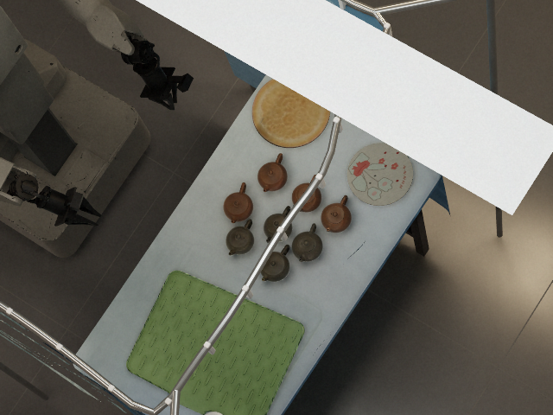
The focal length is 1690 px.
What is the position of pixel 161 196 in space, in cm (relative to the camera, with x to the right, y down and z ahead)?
(-36.7, -3.4, 538.5)

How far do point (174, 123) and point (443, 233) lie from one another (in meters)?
0.942

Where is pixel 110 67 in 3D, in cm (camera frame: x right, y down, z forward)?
(-54.4, -46.0, 554.1)

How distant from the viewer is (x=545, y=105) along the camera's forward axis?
5.299m

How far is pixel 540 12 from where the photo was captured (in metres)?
5.392

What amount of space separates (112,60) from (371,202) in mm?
1388

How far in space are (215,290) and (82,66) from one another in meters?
1.349

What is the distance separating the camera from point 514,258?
16.961 ft

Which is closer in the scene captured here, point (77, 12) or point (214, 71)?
point (77, 12)

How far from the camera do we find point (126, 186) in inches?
213.03

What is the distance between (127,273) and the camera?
5324 mm

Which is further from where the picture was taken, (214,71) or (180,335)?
(214,71)

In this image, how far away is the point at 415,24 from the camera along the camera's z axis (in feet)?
17.843

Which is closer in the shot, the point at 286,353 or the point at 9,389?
the point at 286,353

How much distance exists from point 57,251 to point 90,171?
27.4 cm

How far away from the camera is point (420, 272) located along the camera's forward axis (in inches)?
204.59

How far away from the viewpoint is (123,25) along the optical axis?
173.15 inches
